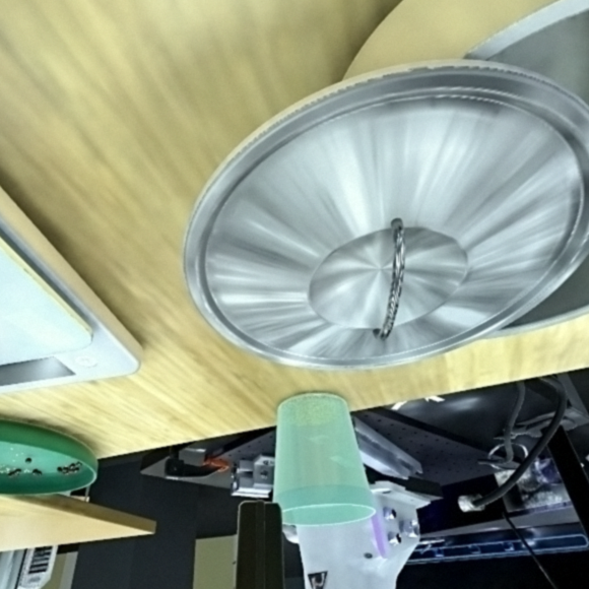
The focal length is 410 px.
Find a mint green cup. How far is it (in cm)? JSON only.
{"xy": [335, 489], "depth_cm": 27.8}
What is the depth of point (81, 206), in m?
0.177
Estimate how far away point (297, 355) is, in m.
0.163
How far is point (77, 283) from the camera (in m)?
0.201
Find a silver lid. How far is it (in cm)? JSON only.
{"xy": [493, 176], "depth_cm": 9.6}
